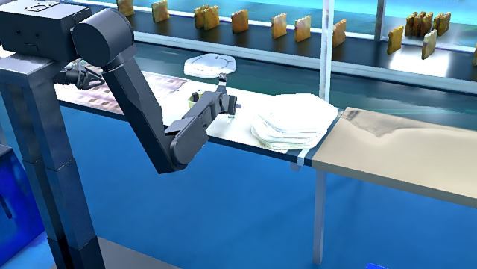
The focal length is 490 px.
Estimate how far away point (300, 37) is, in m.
2.505
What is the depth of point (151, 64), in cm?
234.5
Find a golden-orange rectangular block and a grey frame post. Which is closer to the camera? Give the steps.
Golden-orange rectangular block: at (302, 34), depth ≈ 251.3 cm
Grey frame post: at (329, 27), depth ≈ 167.3 cm
Comparison: 167.3 < 251.3
Closer to the camera: grey frame post
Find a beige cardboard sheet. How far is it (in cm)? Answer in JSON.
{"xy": [390, 152], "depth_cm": 157.8}
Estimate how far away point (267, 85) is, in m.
2.085
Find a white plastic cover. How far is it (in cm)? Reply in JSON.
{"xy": [264, 125], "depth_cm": 164.0}
